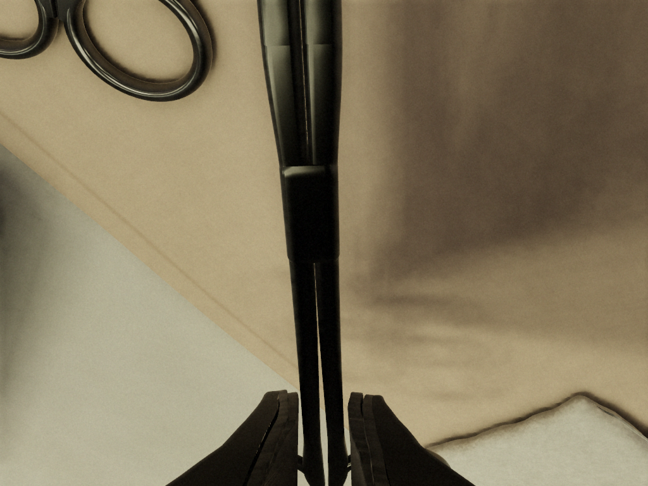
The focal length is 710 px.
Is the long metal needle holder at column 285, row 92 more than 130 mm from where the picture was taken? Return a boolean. False
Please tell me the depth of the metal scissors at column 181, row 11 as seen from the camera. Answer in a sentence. The camera is separated from the metal scissors at column 181, row 11 by 118 mm.
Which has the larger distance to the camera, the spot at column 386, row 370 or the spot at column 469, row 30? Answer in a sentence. Of the spot at column 386, row 370 and the spot at column 469, row 30, the one with the larger depth is the spot at column 386, row 370.
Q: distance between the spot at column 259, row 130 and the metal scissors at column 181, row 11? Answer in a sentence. The metal scissors at column 181, row 11 lie at a distance from the spot at column 259, row 130 of about 28 mm.
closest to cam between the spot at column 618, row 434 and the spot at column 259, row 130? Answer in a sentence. Weighing the spot at column 618, row 434 against the spot at column 259, row 130 for camera distance, the nearer is the spot at column 259, row 130.
